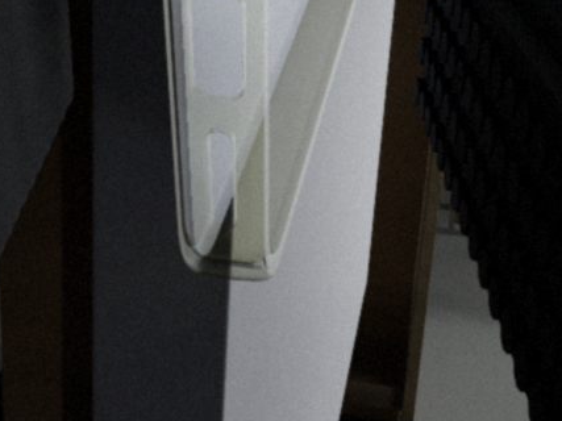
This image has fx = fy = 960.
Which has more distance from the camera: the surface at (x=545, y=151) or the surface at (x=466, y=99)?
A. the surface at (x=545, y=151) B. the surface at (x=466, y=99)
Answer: B
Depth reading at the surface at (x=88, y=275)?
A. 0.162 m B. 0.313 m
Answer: A
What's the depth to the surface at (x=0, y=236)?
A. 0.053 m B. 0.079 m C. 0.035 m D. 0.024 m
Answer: B
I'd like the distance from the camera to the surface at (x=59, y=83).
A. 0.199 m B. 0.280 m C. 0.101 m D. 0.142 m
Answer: C
